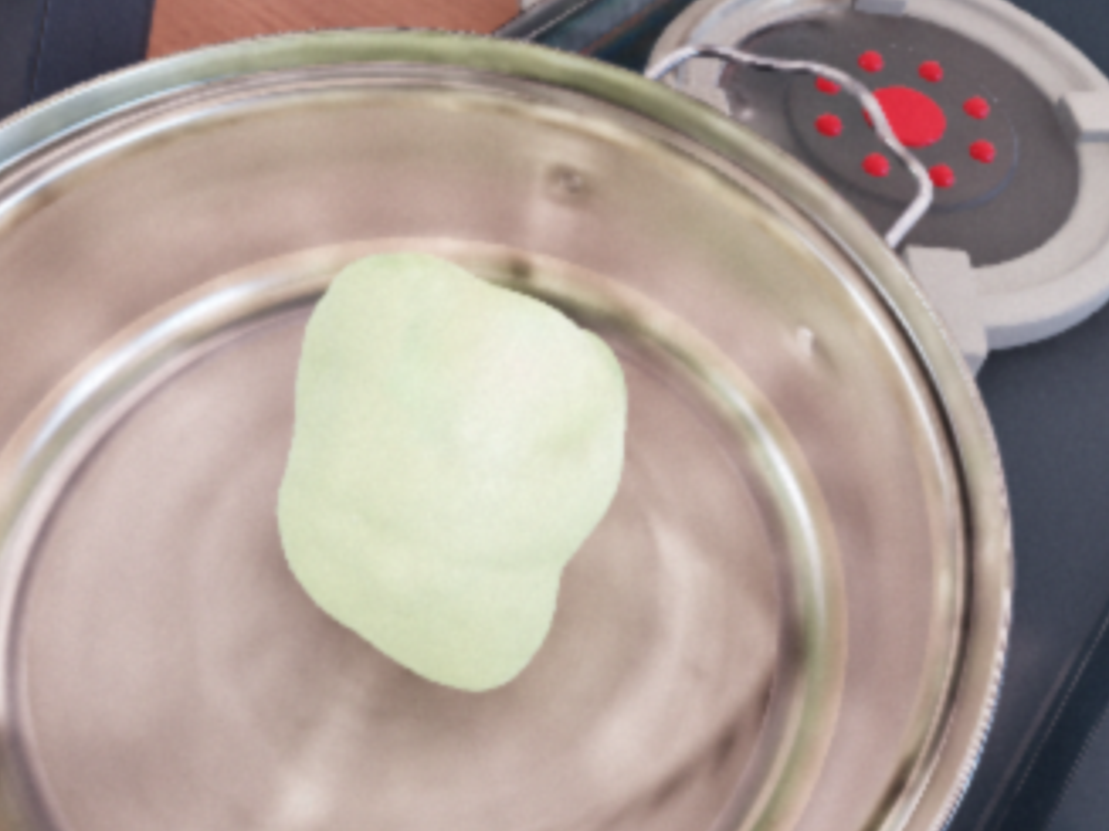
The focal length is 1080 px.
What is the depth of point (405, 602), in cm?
8.8
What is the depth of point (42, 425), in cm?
11.1
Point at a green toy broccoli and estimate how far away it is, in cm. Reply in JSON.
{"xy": [486, 449], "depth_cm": 8.5}
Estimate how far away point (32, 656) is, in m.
0.101
